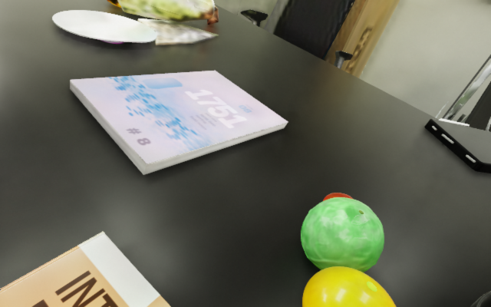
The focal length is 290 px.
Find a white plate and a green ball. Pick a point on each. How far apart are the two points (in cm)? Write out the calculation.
White plate: pixel (113, 33), depth ~ 65.3 cm
Green ball: pixel (362, 242), depth ~ 25.3 cm
Offset across the image ~ 52.4 cm
Depth offset = 65.3 - 25.3 = 40.0 cm
Straight-line distance = sqrt(offset across the image**2 + depth offset**2) = sqrt(52.4**2 + 40.0**2) = 65.9 cm
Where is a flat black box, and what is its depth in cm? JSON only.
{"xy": [466, 138], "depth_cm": 70.4}
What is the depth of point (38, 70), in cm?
44.7
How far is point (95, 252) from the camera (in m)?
0.200
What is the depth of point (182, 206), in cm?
31.5
